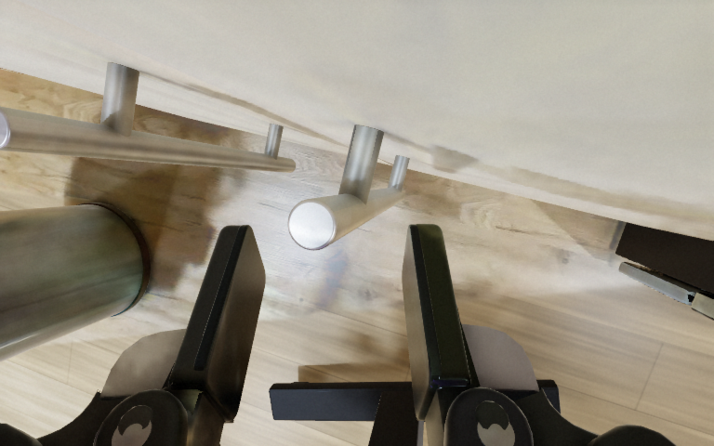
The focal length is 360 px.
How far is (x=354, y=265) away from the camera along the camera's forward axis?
818mm

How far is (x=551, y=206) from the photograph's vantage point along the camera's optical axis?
72.0 cm

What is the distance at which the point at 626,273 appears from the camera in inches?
24.65

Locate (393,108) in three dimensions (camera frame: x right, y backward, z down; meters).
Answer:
(0.007, -0.066, -0.021)

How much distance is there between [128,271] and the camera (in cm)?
86.4

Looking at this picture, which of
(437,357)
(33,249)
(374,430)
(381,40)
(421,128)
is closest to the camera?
(381,40)

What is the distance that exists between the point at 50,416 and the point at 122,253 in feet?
2.119

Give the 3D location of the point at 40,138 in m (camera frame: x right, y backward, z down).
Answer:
(-0.089, -0.102, -0.024)

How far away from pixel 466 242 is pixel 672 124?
0.755m

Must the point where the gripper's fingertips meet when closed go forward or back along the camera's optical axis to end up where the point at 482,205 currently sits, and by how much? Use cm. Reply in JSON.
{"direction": "forward", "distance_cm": 65.4}

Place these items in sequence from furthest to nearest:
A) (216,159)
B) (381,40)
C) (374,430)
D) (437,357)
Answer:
1. (374,430)
2. (216,159)
3. (437,357)
4. (381,40)

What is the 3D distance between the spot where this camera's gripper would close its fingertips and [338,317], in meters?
0.778

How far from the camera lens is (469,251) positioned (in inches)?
30.02

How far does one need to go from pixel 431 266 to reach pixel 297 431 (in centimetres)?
98.4

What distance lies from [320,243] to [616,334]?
86.1 centimetres

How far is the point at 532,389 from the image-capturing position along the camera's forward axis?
0.199ft

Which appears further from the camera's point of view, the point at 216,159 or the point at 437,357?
the point at 216,159

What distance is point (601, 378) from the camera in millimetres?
739

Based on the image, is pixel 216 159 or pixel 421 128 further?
pixel 216 159

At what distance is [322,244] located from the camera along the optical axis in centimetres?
8.0

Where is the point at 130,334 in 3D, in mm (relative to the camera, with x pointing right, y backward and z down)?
(-607, -969, 301)

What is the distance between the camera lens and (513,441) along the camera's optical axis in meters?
0.049

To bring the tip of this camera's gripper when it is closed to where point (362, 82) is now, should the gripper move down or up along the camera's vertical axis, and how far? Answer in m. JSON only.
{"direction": "up", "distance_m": 0.027}

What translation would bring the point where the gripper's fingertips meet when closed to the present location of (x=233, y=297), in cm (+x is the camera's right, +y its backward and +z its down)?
(-1.9, 2.0, 0.8)

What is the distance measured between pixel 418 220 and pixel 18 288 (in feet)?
2.467

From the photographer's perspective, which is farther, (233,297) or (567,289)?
(567,289)

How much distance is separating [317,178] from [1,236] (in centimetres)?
58.7
